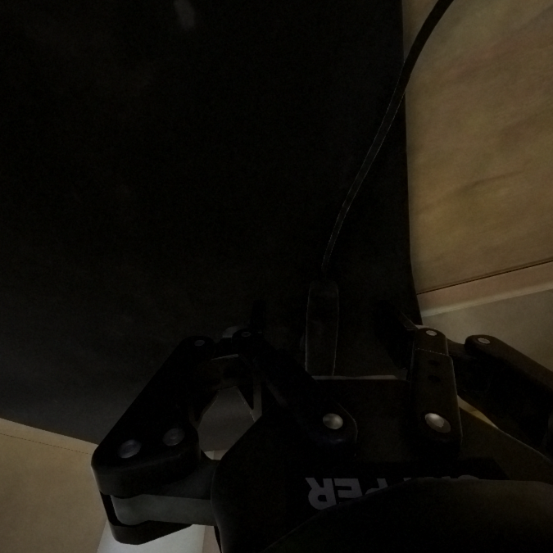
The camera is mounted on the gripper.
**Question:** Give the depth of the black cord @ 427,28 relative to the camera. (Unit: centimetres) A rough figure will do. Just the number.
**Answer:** 7

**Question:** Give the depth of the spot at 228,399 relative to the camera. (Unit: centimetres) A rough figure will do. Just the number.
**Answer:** 23

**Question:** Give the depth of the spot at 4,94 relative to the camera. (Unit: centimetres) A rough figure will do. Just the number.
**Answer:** 10

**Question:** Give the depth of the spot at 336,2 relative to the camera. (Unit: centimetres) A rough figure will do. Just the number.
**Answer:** 8

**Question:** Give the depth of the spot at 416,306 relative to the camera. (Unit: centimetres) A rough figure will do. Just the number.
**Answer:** 16

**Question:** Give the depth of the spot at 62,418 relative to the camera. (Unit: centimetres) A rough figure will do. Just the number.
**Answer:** 28

